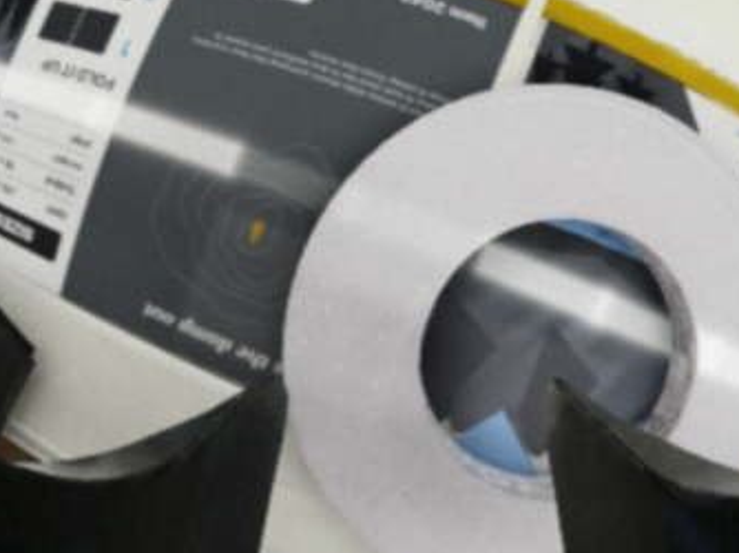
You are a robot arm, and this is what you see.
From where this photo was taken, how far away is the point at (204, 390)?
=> 0.221 meters
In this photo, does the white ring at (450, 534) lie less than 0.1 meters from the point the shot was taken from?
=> No
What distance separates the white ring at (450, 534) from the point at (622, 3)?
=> 0.223 meters
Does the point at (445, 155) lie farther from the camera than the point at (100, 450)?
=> No
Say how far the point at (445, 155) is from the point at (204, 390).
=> 0.133 meters
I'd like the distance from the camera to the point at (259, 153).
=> 0.215 meters
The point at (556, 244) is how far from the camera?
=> 0.205 meters
